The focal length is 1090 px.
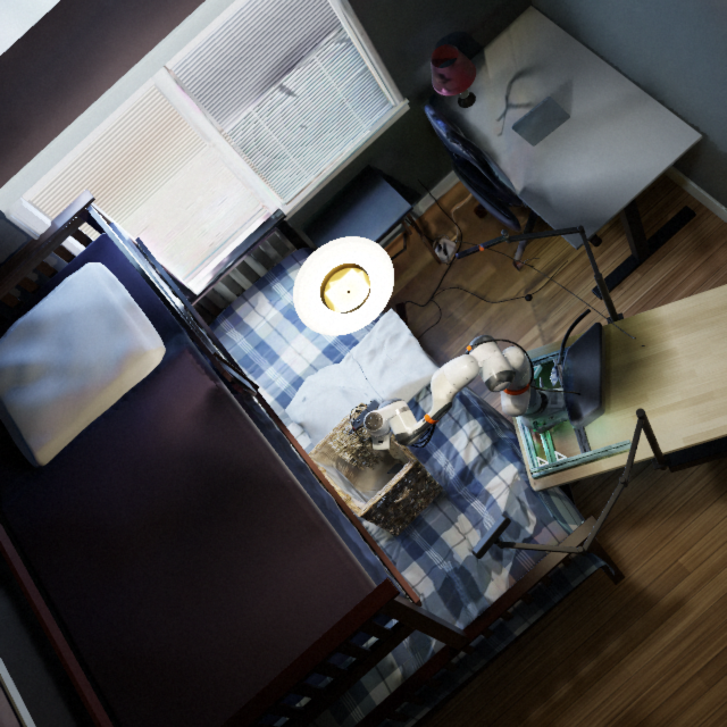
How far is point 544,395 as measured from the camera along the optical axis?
442.4 cm

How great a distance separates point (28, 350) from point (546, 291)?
262.9 centimetres

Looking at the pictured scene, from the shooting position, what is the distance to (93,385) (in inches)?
165.28

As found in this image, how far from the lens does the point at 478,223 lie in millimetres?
5925

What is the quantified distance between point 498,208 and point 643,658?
2136mm

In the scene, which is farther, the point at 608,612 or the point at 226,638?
the point at 608,612

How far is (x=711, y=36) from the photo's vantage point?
408.9 cm

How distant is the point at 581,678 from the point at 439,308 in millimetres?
2027

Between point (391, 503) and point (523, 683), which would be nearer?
point (391, 503)

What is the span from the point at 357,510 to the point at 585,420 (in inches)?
39.72

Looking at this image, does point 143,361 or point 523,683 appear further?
point 523,683

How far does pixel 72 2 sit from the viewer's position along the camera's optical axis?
393.4 centimetres

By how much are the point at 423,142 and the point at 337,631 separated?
301.7cm

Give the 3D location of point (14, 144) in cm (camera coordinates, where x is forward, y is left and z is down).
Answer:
(419.6, 134.2, -84.0)

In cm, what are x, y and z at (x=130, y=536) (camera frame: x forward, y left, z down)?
(391.3, 83.6, 62.0)

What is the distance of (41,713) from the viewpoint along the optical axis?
11.671 feet

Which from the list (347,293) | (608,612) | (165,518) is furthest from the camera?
(608,612)

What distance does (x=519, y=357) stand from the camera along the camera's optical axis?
398.9cm

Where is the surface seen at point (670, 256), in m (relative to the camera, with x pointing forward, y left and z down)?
(5.458, -1.535, -0.536)

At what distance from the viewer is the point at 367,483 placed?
4.787m

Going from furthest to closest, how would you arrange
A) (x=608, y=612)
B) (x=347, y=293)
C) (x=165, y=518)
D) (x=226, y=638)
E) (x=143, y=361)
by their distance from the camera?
(x=608, y=612)
(x=143, y=361)
(x=165, y=518)
(x=226, y=638)
(x=347, y=293)

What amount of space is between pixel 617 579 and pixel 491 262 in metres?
1.813

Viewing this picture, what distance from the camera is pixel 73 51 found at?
13.361 ft
